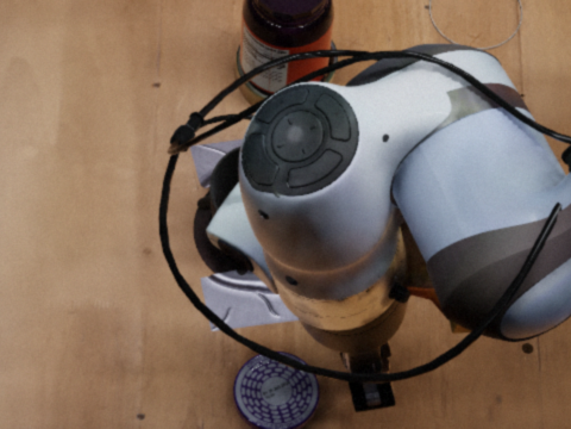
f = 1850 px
> Point (x=89, y=12) — depth (m)?
Estimated at 1.56 m.
> Tell me the depth offset from point (x=271, y=169) to point (x=177, y=203). Give it in m.
0.43 m farther.
> At what distance from the camera does point (x=50, y=78) appear (m)?
The depth is 1.52 m.
> So is point (x=281, y=25) further from the camera than 3 m, would you say?
No
> Point (x=541, y=263) is how far from the camera (m)?
I'd say 1.02 m.
